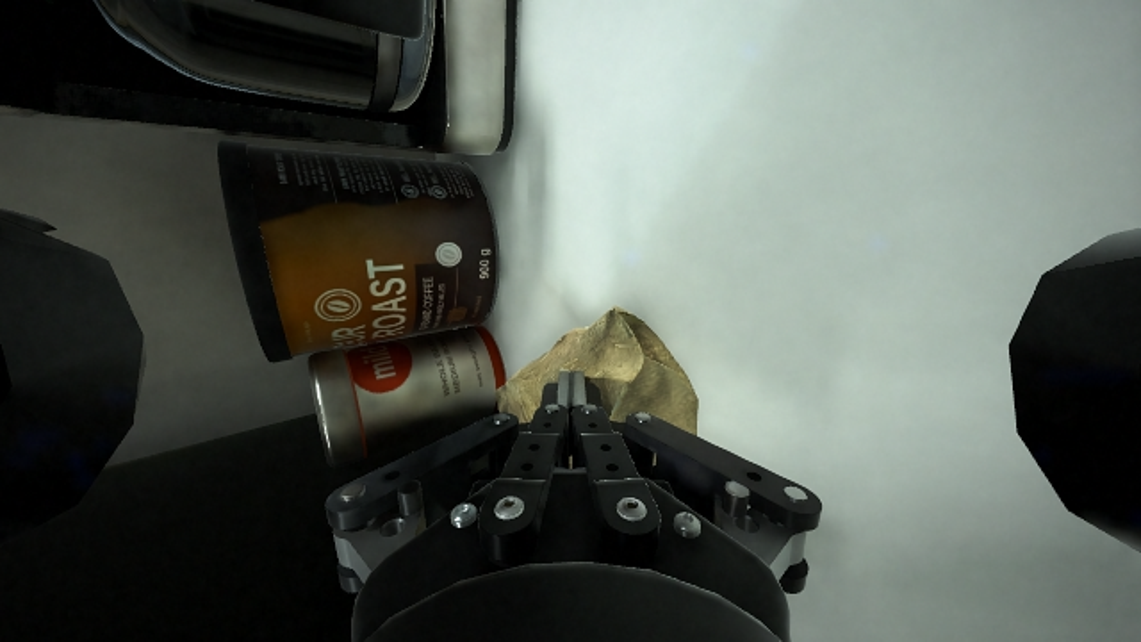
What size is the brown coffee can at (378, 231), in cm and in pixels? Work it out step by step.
True size ≈ 14.1 cm
Opposite edges: (365, 155), (397, 338)
Size in pixels = √((397 − 365)² + (338 − 155)²) = 186 px
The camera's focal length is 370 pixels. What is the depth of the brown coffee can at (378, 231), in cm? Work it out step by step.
Distance = focal length × true size / size in pixels = 370 × 14.1 / 186 = 28.0 cm
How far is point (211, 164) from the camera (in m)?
0.330
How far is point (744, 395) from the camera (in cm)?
15.1
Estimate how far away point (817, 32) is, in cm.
11.2
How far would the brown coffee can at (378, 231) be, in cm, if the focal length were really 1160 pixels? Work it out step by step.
Distance = focal length × true size / size in pixels = 1160 × 14.1 / 186 = 87.9 cm
